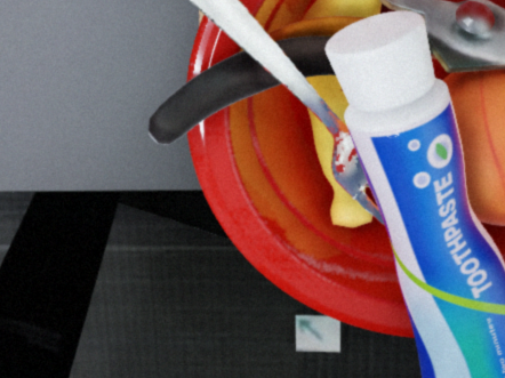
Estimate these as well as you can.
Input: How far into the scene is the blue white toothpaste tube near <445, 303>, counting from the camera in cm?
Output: 34 cm
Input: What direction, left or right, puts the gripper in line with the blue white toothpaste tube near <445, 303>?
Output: Right
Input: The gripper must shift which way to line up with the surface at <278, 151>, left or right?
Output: Right
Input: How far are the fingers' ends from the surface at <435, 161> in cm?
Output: 22 cm
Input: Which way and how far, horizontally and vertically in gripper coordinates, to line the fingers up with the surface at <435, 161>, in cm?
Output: 10 cm to the right; 4 cm down
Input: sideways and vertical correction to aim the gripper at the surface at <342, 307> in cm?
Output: 8 cm to the right; 11 cm down
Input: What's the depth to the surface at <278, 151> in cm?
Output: 39 cm
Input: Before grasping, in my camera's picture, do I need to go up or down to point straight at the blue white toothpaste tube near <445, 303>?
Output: Down
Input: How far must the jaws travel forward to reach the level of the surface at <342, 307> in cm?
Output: 24 cm
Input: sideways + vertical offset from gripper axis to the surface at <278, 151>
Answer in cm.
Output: 6 cm to the right; 6 cm down
